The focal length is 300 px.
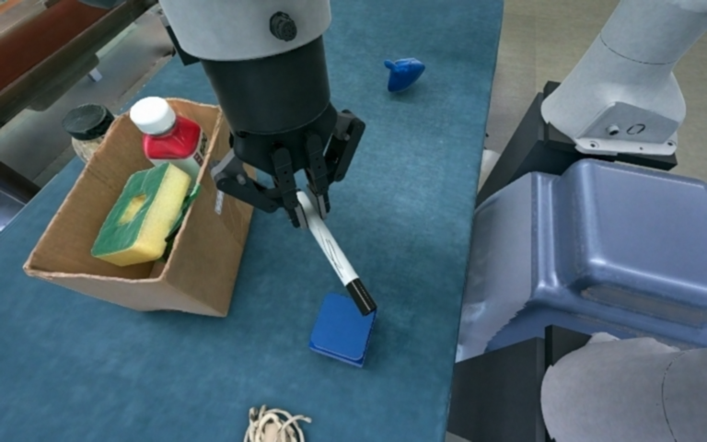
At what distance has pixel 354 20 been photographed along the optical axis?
769mm

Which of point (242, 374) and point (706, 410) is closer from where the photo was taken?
point (706, 410)

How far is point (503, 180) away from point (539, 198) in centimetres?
17.6

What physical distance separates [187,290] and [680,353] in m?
0.442

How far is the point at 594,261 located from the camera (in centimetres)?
41.3

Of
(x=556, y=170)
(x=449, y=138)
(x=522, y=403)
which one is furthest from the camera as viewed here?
(x=556, y=170)

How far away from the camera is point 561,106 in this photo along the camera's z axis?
53.4 cm

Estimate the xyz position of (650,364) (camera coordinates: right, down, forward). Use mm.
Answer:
(249, 120, 253)

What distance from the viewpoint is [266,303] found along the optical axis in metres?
0.414

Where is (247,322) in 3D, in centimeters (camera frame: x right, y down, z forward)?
(-14.1, 13.5, 40.2)

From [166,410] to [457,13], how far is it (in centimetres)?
99.5

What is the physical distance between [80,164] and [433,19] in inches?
32.81

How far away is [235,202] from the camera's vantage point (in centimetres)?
42.5

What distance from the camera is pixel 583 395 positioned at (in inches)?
11.74

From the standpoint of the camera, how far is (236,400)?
35.8cm

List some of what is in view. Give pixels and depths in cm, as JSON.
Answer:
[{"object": "small blue container", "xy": [403, 77], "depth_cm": 56.3}, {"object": "blue block", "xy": [341, 339], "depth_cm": 33.2}]

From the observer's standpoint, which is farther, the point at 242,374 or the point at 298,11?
the point at 242,374

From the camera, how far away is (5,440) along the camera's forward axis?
0.342 metres
